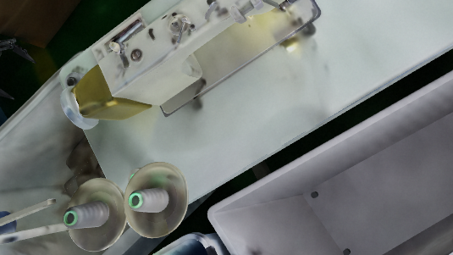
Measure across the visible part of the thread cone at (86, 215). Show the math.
True size ≈ 5.0 cm
Edges: (83, 204), (89, 227)
Size in the image = √((89 − 83)² + (227 − 204)²) = 24 px
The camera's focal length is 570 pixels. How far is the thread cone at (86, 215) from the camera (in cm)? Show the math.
Distance from the camera = focal length × true size ÷ size in the image = 570 × 5.0 ÷ 24 = 118.8 cm
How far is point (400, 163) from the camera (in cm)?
175.6
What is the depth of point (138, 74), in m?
1.307
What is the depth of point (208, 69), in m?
1.478
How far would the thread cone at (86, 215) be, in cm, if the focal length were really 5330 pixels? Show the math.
Distance from the camera = focal length × true size ÷ size in the image = 5330 × 5.0 ÷ 24 = 1110.4 cm
